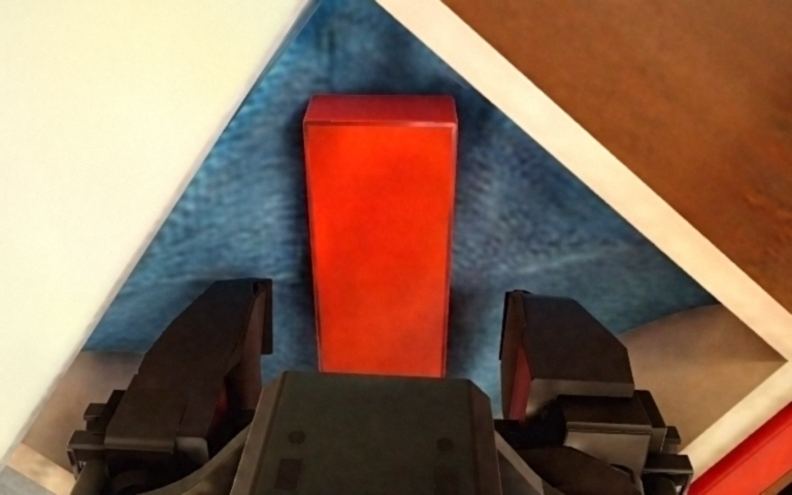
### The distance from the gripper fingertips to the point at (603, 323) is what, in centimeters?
5.1 centimeters

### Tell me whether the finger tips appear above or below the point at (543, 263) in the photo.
below

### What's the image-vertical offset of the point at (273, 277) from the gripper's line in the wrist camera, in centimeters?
0.3 centimeters up

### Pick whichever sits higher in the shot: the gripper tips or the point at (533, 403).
the gripper tips

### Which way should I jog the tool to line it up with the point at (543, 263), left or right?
right

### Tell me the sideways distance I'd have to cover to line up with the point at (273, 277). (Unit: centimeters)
2.6 centimeters left

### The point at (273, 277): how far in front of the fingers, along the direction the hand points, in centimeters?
1.0 centimeters

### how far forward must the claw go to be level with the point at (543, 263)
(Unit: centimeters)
0.6 centimeters

